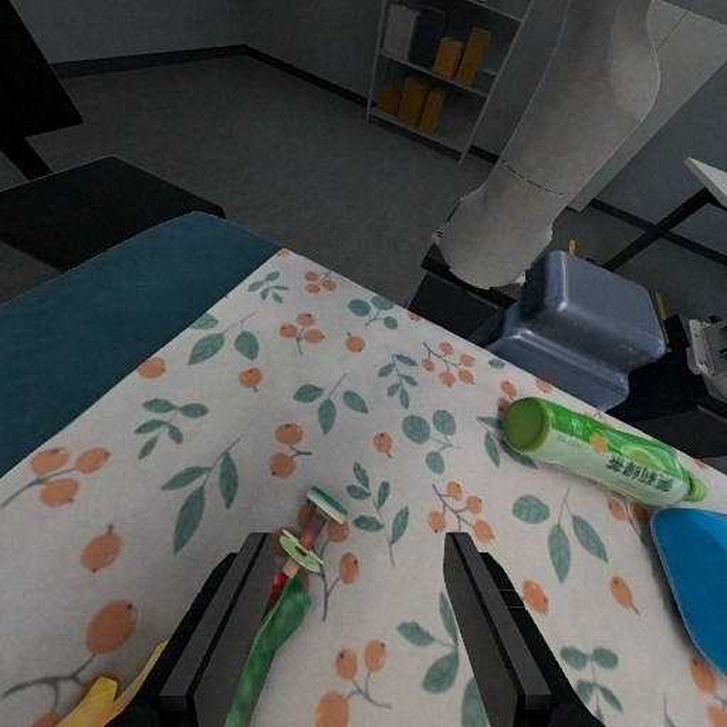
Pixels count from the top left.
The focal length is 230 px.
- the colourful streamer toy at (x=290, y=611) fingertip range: 167 mm
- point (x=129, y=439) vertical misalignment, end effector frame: 25 mm down
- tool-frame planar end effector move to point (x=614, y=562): 264 mm to the right and 167 mm down
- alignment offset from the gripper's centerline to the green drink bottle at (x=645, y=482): 286 mm to the right and 77 mm down
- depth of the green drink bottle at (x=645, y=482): 232 mm
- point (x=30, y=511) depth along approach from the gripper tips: 87 mm
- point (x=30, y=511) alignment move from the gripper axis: 256 mm to the left and 63 mm down
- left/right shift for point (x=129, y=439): 214 mm to the left
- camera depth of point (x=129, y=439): 211 mm
